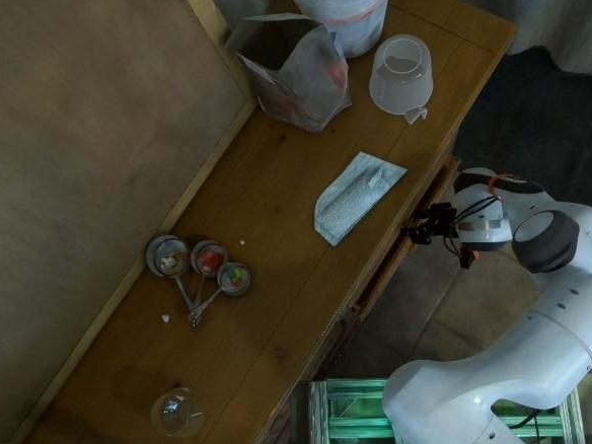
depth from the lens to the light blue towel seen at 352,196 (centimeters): 118.6
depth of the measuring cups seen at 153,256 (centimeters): 123.0
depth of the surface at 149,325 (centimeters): 120.5
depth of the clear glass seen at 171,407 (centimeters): 114.3
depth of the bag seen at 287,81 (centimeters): 105.5
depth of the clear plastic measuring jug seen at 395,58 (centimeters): 113.7
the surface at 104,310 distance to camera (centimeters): 119.2
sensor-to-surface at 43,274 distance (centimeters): 98.4
